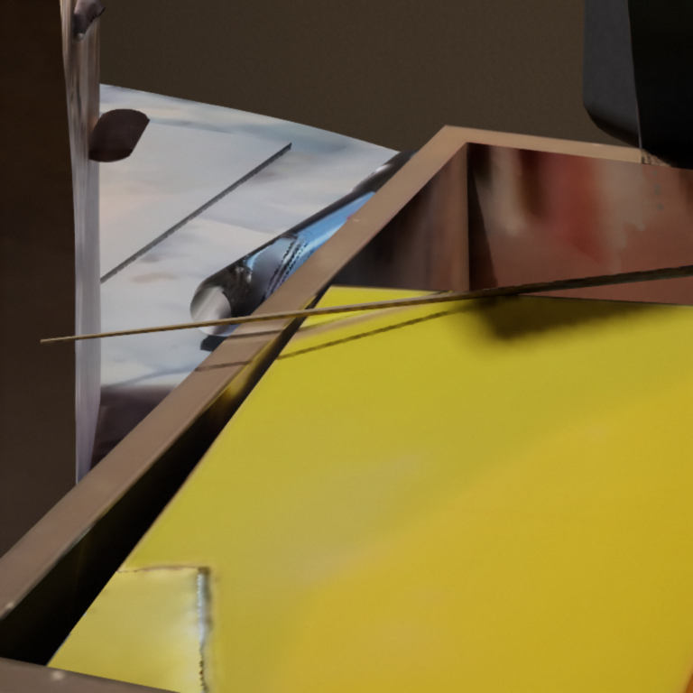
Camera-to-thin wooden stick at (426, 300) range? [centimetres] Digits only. 56.4
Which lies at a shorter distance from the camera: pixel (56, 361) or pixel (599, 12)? pixel (56, 361)
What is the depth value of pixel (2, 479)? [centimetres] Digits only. 64.0
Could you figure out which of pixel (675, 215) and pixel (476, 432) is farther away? pixel (675, 215)
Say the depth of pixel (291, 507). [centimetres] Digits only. 50.3
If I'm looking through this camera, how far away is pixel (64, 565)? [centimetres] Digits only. 48.2
